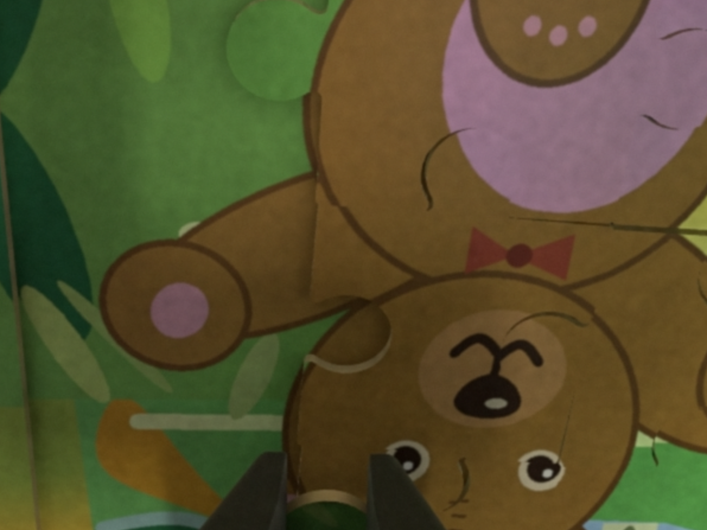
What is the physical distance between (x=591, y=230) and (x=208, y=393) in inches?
2.44

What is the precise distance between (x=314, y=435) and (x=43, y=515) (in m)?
0.05

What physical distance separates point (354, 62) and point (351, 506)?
0.06 m

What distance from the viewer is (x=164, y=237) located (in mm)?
130

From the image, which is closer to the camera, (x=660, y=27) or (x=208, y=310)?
(x=660, y=27)

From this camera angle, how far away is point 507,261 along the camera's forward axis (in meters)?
0.13

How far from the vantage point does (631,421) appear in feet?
0.47

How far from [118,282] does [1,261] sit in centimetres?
1.6

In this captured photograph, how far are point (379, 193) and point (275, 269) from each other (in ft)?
0.06

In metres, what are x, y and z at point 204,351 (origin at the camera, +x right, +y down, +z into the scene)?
(-0.022, 0.013, 0.139)

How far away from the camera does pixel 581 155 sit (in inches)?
4.83

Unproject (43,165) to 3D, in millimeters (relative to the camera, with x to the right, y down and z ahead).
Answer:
(-42, -13, 125)

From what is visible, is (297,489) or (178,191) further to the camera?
(297,489)

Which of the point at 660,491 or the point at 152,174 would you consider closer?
the point at 152,174

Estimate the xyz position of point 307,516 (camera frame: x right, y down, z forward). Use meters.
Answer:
(-0.006, 0.031, 0.115)

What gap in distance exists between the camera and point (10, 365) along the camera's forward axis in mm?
137

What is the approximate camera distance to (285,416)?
0.14 metres

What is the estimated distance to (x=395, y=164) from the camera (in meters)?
0.12

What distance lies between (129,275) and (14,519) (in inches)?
1.94

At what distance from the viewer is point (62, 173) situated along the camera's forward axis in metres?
0.12

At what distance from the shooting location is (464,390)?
0.459 ft
